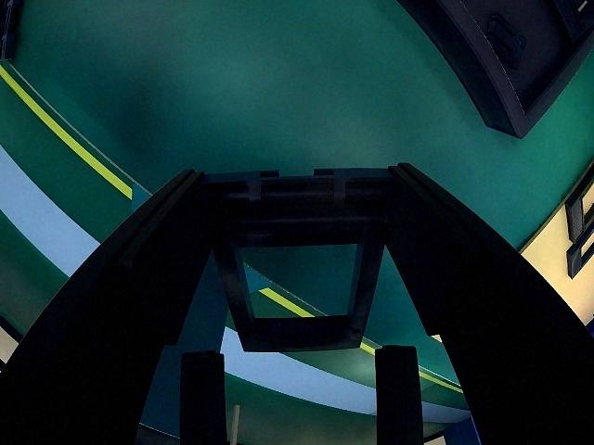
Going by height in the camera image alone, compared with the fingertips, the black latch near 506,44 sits higher.
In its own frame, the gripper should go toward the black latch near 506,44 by 4 in right and 3 in up.
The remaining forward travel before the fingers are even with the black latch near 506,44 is 1 in.
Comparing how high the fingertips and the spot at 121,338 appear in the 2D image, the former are higher.
